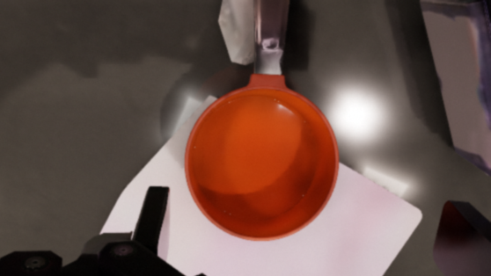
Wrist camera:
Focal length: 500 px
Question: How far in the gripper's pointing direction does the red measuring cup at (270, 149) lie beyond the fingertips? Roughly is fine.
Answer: 0.09 m

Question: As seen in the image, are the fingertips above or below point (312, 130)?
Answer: below

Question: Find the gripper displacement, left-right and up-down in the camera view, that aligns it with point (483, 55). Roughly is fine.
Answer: right 0.08 m, then up 0.04 m

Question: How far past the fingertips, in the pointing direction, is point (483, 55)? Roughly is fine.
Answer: 0.04 m

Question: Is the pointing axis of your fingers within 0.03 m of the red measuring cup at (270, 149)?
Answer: yes

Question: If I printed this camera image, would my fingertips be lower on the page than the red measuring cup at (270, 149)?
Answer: yes

